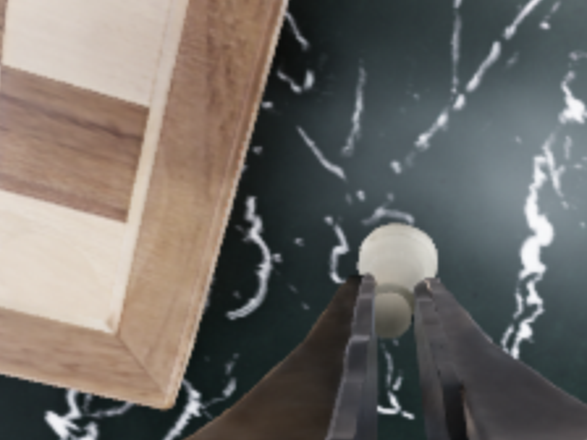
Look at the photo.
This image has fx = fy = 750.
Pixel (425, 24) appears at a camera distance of 17.9 cm.
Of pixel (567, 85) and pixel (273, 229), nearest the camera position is pixel (567, 85).
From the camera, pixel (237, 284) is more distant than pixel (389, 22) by 4.1 cm.
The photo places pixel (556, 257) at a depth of 20.7 cm.
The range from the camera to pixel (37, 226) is 18.7 cm.
